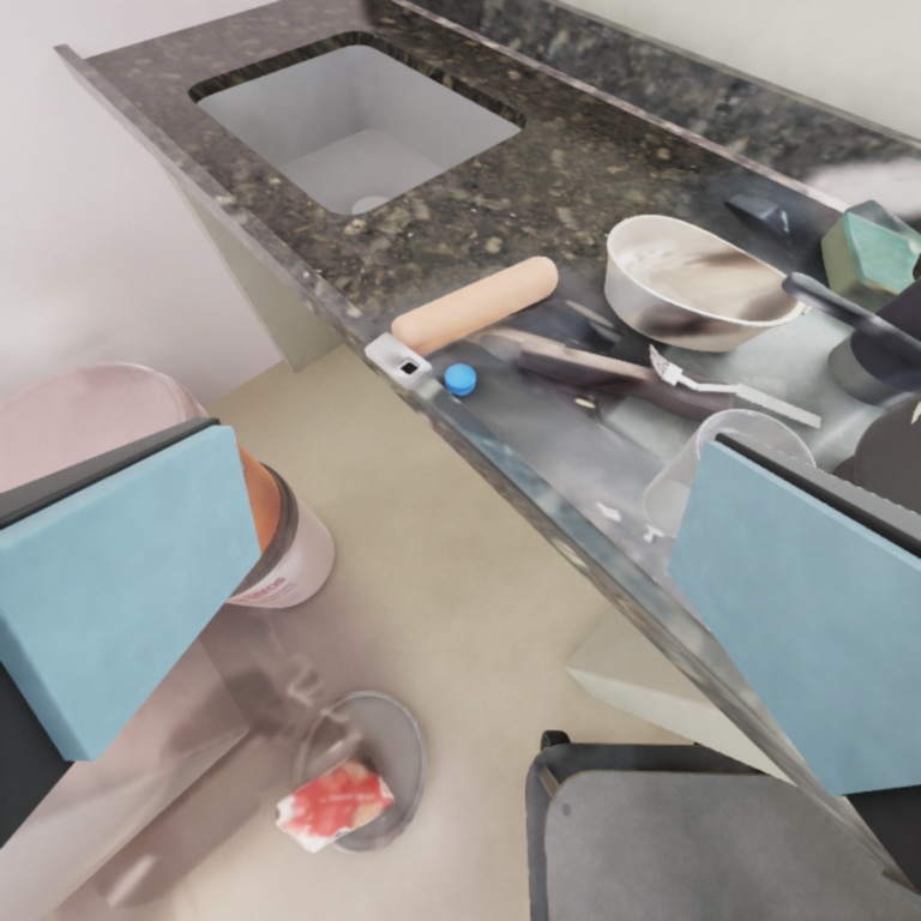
> How far away from the viewer does the small white block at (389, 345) sit? Round it. Tell me briefly.
About 35 cm.
> How far away from the viewer does the fork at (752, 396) sit? Round it. Tell me briefly.
About 34 cm.
> How far away from the viewer does the tan rounded rod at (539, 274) sit? Round it. Tell me briefly.
About 38 cm.
> How far away from the viewer does the dark flat utensil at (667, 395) sit? Round it. Tell me briefly.
About 34 cm.
> How far away from the viewer does the surface at (918, 413) sit? Round it. Tell me briefly.
About 25 cm.
> How far away from the viewer does the surface at (732, 694) sit? Round it. Tell me briefly.
About 24 cm.
